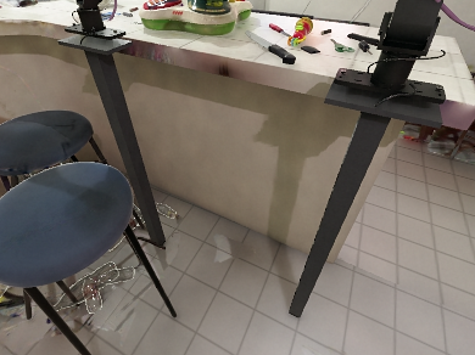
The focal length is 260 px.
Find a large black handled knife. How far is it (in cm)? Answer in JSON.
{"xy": [289, 57], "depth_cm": 72.3}
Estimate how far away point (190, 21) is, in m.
0.908
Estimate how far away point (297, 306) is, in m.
1.198
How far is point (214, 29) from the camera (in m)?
0.905
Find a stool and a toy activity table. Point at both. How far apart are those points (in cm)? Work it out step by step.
Stool: pixel (46, 234), depth ≈ 69.2 cm
Toy activity table: pixel (214, 3), depth ≈ 90.2 cm
Gap in the image plane ≈ 84.8 cm
Depth gap = 90.2 - 69.2 = 21.0 cm
Total distance = sqrt(gap in the image plane^2 + depth gap^2) = sqrt(84.8^2 + 21.0^2) = 87.4 cm
